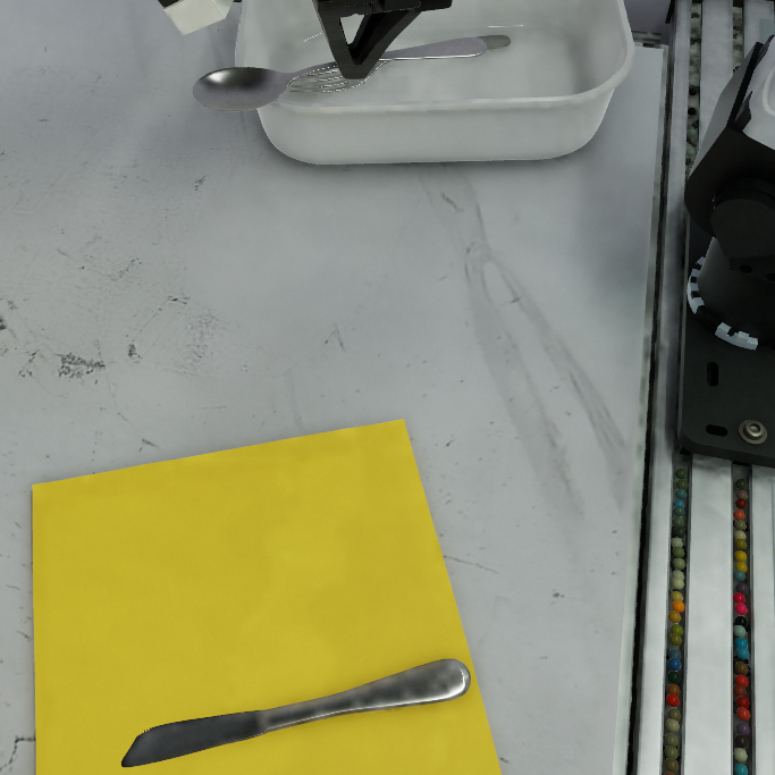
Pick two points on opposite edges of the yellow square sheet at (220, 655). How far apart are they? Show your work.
Physical size: about 20.3 cm
Endpoints: (35, 688), (459, 614)
Size in pixels = sqrt((459 - 35)^2 + (688 - 614)^2) = 430 px
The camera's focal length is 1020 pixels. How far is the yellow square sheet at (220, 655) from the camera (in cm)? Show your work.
Distance from the camera = focal length * physical size / size in pixels = 1020 * 20.3 / 430 = 48.2 cm
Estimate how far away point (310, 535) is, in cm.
51.9
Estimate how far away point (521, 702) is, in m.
0.465
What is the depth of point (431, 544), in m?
0.513
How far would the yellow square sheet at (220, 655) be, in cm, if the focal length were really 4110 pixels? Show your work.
Distance from the camera = focal length * physical size / size in pixels = 4110 * 20.3 / 430 = 194.0 cm
